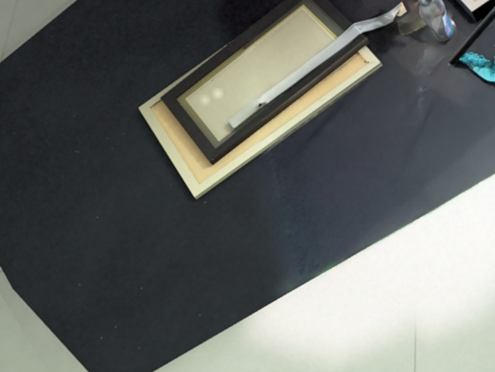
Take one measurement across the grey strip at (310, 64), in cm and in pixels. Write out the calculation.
True span ≈ 49.3 cm
Endpoints: (228, 121), (401, 3)
Span in the image = sqrt((401 - 228)^2 + (121 - 3)^2) = 209 px
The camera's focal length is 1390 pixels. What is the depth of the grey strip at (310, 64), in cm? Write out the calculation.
Depth = focal length * true span / span in the image = 1390 * 49.3 / 209 = 327.9 cm
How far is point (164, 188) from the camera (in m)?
3.195
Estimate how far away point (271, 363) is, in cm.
277.2
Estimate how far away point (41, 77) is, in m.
3.631
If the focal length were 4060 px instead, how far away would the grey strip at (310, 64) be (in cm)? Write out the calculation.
Depth = focal length * true span / span in the image = 4060 * 49.3 / 209 = 957.7 cm
